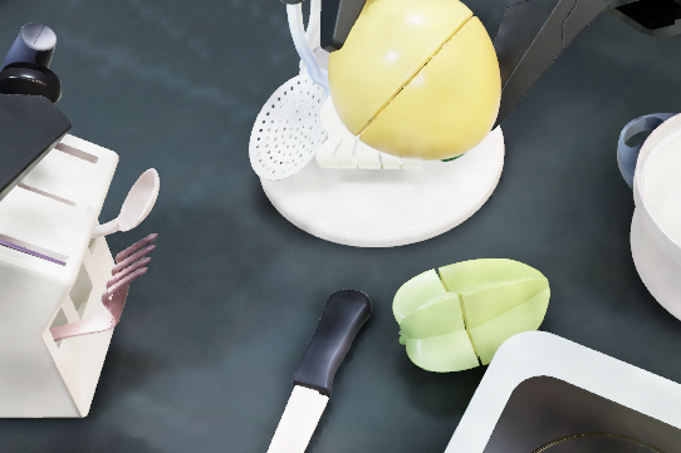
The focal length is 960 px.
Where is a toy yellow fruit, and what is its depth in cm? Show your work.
Pixel: (445, 88)
Edges: (328, 75), (499, 75)
Span in pixels = 499 - 328 = 171 px
Real span ≈ 5.0 cm
Distance = focal length · real span / span in pixels = 960 · 5.0 / 171 = 28.1 cm
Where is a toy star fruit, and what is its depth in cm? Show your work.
Pixel: (473, 328)
Edges: (461, 262), (486, 363)
Span in pixels = √((486 - 461)² + (363 - 262)²) = 104 px
Real span ≈ 4.8 cm
Distance = focal length · real span / span in pixels = 960 · 4.8 / 104 = 44.3 cm
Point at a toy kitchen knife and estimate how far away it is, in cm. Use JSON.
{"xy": [332, 325], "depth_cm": 45.2}
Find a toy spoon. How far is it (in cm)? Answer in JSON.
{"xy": [133, 201], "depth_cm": 42.8}
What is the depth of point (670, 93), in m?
0.584
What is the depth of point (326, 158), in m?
0.481
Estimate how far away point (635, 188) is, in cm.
45.6
